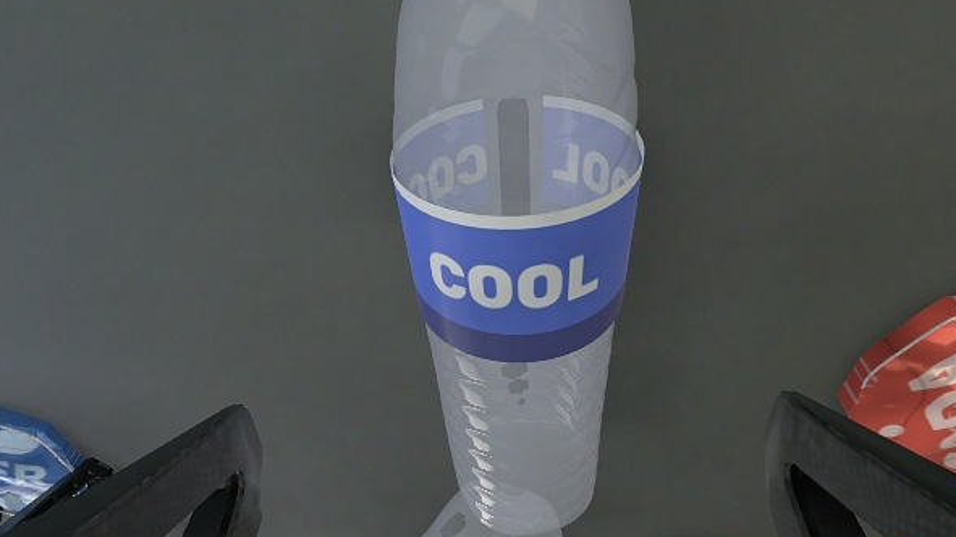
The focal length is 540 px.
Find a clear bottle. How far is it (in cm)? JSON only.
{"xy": [528, 23], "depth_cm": 9.3}
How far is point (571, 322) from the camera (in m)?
0.134
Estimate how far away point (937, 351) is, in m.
0.205
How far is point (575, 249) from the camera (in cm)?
11.9
